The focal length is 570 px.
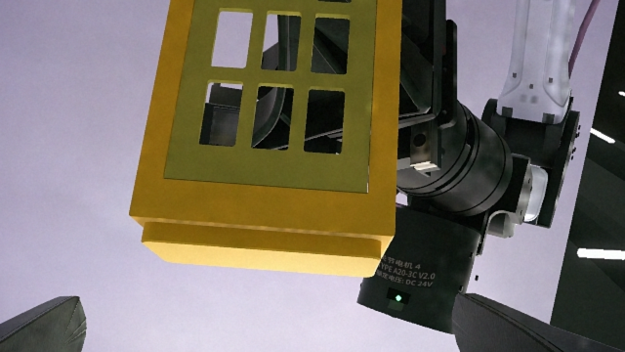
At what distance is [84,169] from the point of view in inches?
33.77

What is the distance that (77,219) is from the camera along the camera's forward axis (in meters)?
0.885

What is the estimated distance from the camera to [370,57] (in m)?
0.149

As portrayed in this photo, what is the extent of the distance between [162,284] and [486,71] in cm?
61.0

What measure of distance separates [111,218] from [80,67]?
234 millimetres

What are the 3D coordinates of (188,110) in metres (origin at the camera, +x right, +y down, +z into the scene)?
(-0.031, -0.016, 0.145)

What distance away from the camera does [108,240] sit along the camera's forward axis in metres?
0.901

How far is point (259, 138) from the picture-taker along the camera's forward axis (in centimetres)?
26.4

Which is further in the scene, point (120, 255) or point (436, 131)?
point (120, 255)

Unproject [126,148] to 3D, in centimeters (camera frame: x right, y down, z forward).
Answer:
(-27.7, -4.1, 85.1)

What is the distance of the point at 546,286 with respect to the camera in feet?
3.267

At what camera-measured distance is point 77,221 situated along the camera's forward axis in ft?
2.906

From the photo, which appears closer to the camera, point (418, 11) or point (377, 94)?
point (377, 94)

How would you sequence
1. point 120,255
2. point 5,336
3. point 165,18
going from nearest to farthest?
point 5,336 → point 165,18 → point 120,255

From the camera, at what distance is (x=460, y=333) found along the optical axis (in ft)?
0.473

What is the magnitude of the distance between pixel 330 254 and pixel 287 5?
0.069m

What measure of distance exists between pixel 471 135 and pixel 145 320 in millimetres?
794
